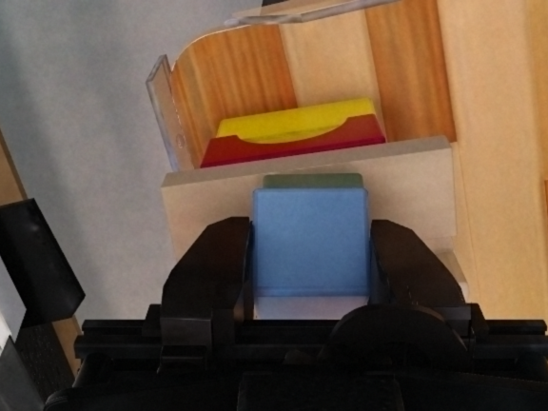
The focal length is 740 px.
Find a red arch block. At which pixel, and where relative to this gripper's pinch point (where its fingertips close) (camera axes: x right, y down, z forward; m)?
[350,132], offset (0.015, -0.036, 0.046)

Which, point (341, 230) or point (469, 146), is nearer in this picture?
point (341, 230)

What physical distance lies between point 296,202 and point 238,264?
0.031 metres

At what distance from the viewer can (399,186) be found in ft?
0.732

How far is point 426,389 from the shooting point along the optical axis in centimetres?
13.4

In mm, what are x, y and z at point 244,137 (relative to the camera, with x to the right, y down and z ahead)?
(-11, -25, 267)

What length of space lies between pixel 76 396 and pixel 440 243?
0.582ft

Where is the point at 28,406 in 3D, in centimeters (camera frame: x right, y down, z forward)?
(-10.9, 8.9, 33.1)

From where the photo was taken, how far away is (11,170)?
701 mm

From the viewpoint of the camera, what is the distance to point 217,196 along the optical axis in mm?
225

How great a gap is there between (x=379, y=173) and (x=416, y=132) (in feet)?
0.263

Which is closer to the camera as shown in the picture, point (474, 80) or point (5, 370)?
point (474, 80)

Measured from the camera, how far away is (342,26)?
0.278m

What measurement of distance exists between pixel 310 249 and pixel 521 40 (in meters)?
0.147

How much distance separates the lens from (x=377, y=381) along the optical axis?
5.13 inches

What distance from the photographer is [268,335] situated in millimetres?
154

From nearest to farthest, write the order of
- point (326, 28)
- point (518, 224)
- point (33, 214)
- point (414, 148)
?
1. point (414, 148)
2. point (326, 28)
3. point (518, 224)
4. point (33, 214)

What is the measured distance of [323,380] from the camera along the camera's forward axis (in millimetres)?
131
